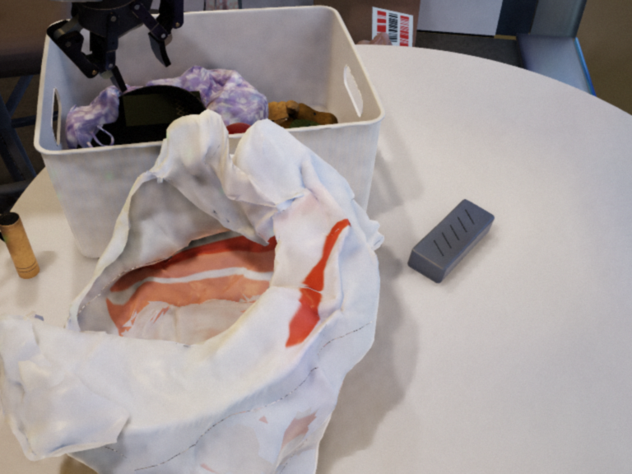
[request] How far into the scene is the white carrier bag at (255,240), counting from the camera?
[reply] 0.75 m.
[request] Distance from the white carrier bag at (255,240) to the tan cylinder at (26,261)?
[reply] 0.28 m.
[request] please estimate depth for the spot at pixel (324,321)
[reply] 0.61 m.
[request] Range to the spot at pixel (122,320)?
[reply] 0.78 m.
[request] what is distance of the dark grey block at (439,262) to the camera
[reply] 0.84 m.
